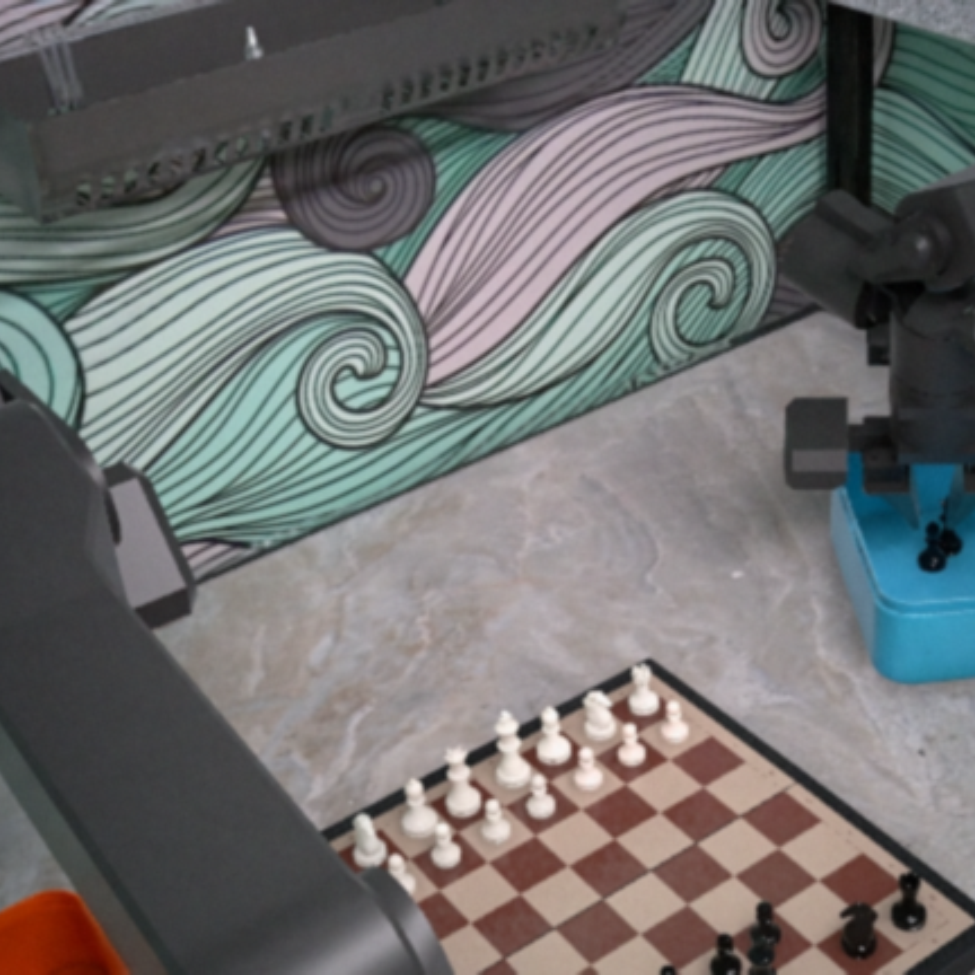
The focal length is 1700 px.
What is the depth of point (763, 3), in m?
1.364
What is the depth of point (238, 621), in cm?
115.4
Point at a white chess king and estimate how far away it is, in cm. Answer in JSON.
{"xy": [520, 775], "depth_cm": 96.2}
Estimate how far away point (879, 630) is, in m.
1.029
